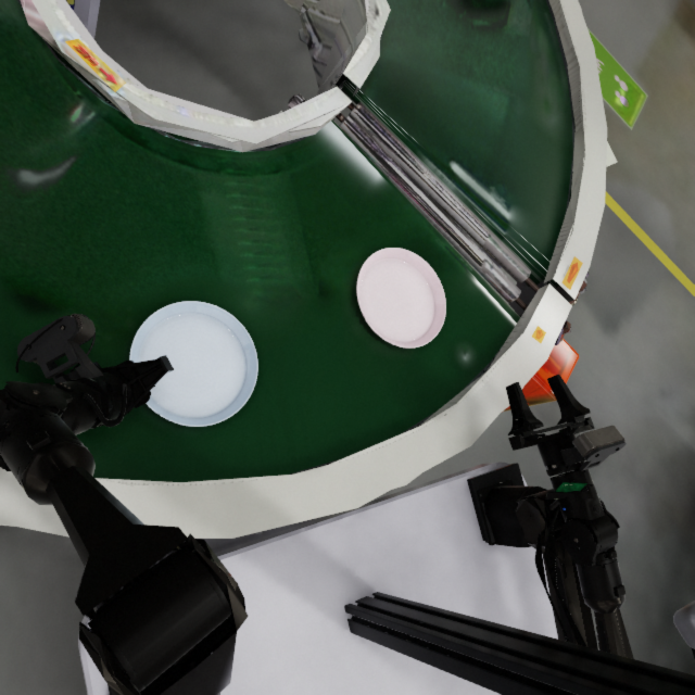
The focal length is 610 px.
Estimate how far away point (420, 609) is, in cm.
81.9
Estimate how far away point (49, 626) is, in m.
1.409
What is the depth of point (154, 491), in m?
0.777
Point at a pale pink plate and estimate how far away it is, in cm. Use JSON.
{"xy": [403, 287], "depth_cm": 107.2}
